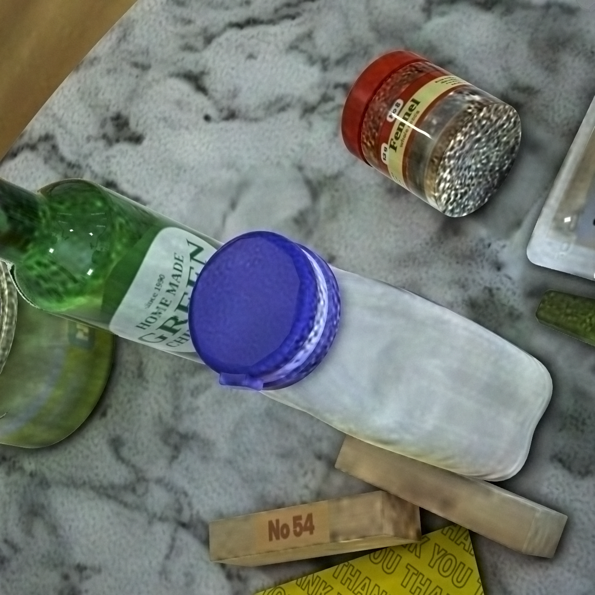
Operator: So how far away from us is the surface at x=86, y=97 in this picture? (Unit: mm)
Robot: 555
Operator: The white bottle at x=381, y=385 vs the wooden block at x=241, y=545, which is nearer the lens?
Robot: white bottle
Operator: I'd like to know the distance between the small jar at x=477, y=136 and the white bottle at x=381, y=385. (Unit: mm)
Robot: 125
Operator: How far off is the surface at x=257, y=150 from whoever took this picture? (Unit: mm)
Robot: 483
Operator: Checking: how far is the small jar at x=477, y=136 from my camera right now? (Unit: mm)
Robot: 387
Operator: please estimate depth for the surface at x=458, y=1
(Unit: mm)
Robot: 443
Operator: Let me know the depth of the surface at x=465, y=219. (Unit: mm)
Robot: 417
